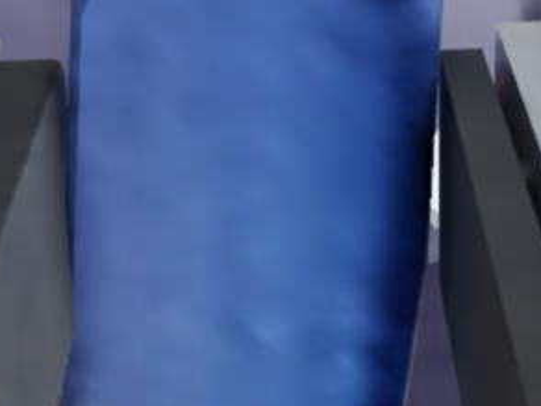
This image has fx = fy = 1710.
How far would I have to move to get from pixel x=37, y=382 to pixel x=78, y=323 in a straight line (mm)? 11 millimeters
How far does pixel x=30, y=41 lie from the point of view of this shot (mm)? 135 millimeters
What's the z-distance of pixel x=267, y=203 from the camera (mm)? 78 millimeters
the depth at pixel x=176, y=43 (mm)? 75 millimeters
